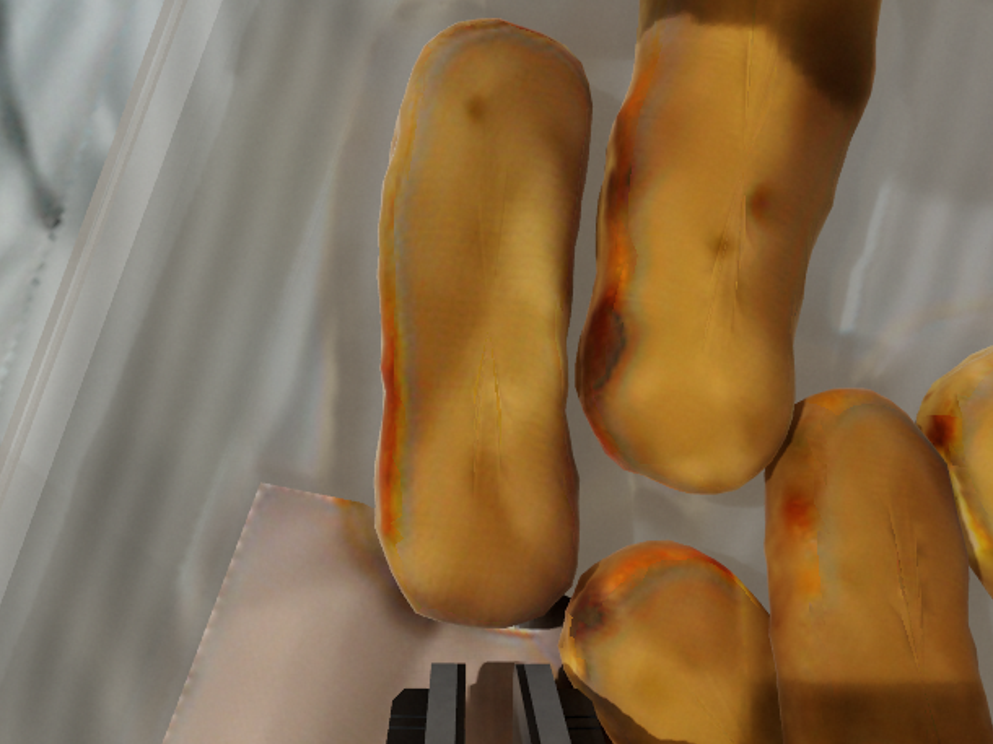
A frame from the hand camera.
how far to strafe and how far to raise or lower to aim at the golden elongated snack located at (508,303)

Right: 3 millimeters, then up: 78 millimeters.

up or down, end-effector frame, gripper line to the spot at (464,518), how far

Up: 39 millimeters.

What is the depth gap between the gripper fingertips and the golden elongated snack located at (508,303), along the approach direction only?

19 millimeters.

Could you estimate how far the spot at (464,518) is from the camera?

209 millimeters.

How much lateral travel brings the tool tip in line with the spot at (464,518)?

Left: 5 millimeters.

